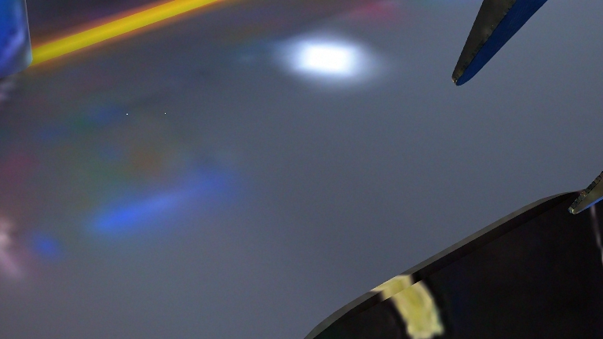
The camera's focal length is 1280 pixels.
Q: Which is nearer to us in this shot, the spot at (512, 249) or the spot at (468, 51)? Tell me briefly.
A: Looks like the spot at (468, 51).
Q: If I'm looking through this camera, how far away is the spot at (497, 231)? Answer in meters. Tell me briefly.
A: Close to 0.512 m.
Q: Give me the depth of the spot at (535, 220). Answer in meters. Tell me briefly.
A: About 0.515 m.
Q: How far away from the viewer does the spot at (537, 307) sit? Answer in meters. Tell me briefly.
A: That's 0.508 m.
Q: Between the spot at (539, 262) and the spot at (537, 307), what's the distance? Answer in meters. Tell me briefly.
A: I get 0.018 m.
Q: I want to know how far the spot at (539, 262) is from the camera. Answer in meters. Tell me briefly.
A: I'd say 0.510 m.
